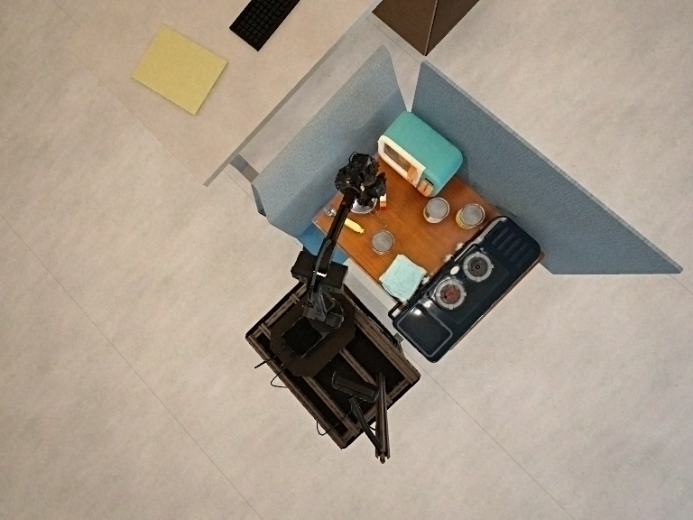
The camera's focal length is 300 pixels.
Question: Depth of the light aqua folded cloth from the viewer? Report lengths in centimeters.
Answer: 92.6 cm

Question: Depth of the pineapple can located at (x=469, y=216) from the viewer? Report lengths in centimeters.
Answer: 87.9 cm

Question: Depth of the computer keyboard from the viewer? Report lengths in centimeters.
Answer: 98.0 cm

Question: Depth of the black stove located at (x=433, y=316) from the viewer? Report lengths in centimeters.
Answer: 87.9 cm

